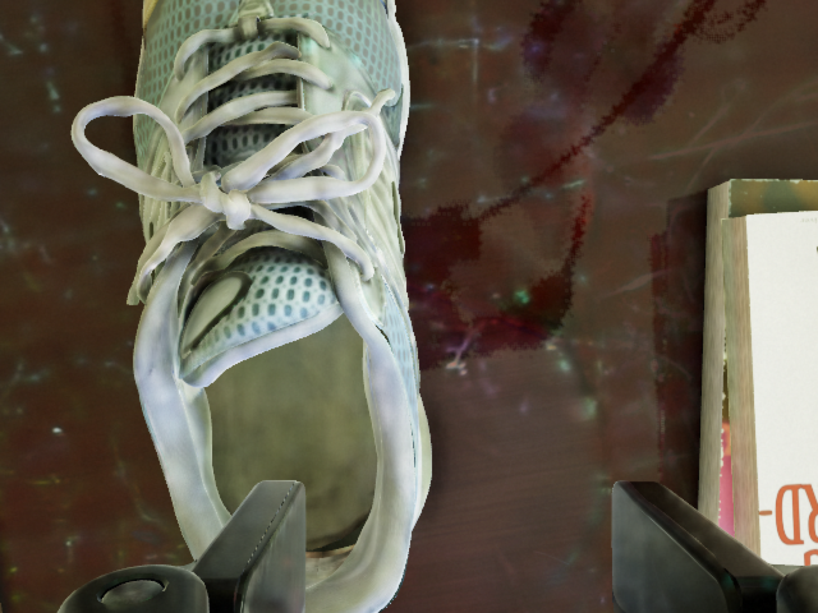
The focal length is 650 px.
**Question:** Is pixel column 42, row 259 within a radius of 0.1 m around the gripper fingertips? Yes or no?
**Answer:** No.

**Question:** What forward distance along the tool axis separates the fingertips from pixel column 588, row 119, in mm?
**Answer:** Pixel column 588, row 119 is 167 mm ahead.

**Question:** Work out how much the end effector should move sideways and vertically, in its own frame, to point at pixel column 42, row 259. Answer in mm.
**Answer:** Go 161 mm to the left and 58 mm up.

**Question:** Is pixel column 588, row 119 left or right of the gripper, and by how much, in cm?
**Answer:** Close to 7 cm to the right.

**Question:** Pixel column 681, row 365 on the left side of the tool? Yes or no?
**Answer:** No.

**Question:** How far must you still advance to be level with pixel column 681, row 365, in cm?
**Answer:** Pixel column 681, row 365 is 17 cm ahead.

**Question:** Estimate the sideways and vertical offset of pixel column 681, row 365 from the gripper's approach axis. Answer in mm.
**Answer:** The sideways and vertical offset from the gripper's axis to pixel column 681, row 365 is 106 mm to the right and 13 mm up.

